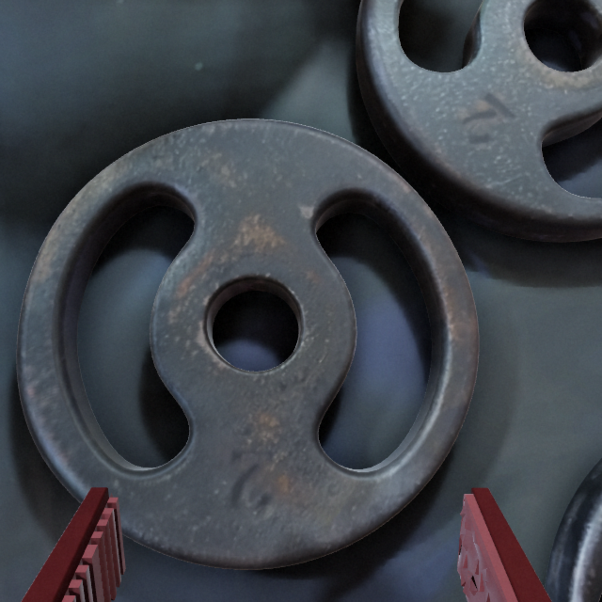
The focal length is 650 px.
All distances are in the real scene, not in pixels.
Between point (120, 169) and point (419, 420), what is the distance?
0.129 m

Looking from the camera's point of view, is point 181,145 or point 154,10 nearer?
point 181,145

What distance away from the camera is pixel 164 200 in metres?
0.230

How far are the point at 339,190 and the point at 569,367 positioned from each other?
0.103 m

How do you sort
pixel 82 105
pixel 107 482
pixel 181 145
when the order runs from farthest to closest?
pixel 82 105
pixel 181 145
pixel 107 482

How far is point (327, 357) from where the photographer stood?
0.208 m

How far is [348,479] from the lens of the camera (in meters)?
0.201

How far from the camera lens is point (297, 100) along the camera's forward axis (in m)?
0.248

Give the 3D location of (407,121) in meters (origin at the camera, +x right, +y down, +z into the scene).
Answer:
(0.036, -0.061, 0.223)

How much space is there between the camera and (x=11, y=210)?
0.774ft

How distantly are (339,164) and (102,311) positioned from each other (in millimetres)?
97

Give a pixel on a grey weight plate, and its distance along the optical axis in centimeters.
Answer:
(245, 216), 21.6 centimeters

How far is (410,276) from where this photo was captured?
0.774ft

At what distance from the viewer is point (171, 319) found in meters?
0.209

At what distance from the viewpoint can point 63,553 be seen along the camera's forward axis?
0.130m

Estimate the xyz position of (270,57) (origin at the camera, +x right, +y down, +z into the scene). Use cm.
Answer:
(-1.2, -9.3, 25.1)

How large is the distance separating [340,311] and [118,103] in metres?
0.117

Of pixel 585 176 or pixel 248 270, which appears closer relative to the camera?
pixel 248 270
